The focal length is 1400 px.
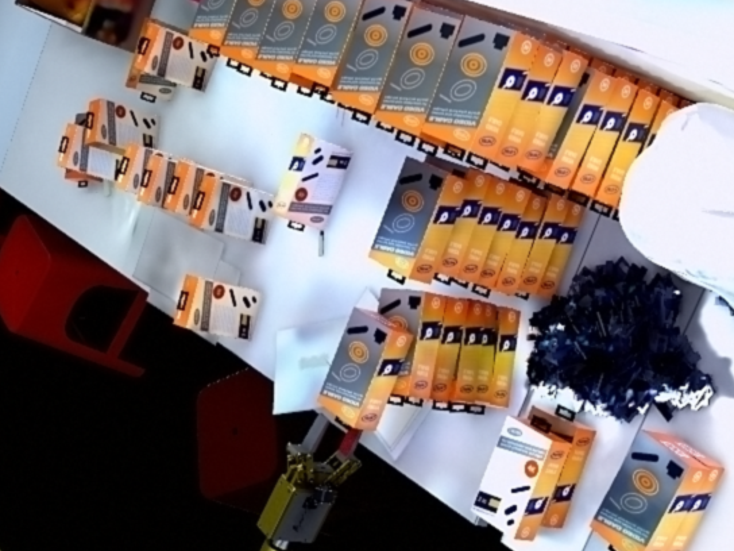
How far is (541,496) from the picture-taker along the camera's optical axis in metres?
2.067

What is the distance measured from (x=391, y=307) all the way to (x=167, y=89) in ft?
3.887

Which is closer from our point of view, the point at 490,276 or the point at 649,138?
the point at 649,138

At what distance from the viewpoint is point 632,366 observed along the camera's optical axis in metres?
2.048

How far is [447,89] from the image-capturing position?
179.2cm

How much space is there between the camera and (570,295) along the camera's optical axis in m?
2.173

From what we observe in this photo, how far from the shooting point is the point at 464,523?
325.3 centimetres

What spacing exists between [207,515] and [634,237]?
2451 millimetres

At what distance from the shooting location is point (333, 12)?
1995 mm

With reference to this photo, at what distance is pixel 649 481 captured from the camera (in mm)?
1904

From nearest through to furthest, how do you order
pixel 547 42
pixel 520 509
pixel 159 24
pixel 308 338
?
pixel 547 42 → pixel 520 509 → pixel 308 338 → pixel 159 24

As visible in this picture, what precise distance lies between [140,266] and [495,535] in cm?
100.1

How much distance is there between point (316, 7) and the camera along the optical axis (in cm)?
202.8

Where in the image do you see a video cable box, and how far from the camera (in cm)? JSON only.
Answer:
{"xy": [366, 363], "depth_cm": 208.5}

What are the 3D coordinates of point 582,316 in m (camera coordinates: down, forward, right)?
(0.063, 2.125, 0.327)

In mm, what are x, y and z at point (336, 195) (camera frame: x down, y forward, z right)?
(-152, 2650, -57)

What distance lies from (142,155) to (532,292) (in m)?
1.065

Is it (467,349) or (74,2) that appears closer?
(467,349)
